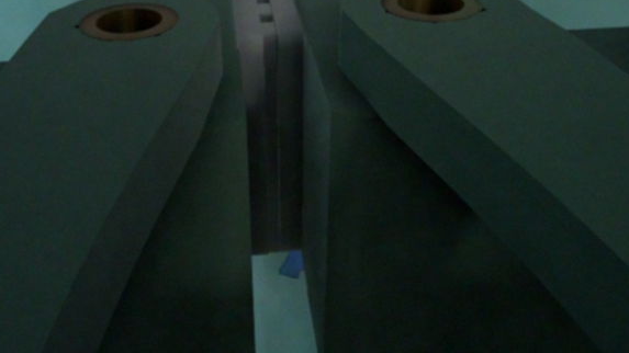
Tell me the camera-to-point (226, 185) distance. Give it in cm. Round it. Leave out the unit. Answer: 4
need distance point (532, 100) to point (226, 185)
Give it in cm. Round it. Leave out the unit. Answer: 2
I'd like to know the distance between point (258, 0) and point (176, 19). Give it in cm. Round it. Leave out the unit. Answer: 2
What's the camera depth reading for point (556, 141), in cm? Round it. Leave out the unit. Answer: 3
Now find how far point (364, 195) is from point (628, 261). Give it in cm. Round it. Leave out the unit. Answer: 2
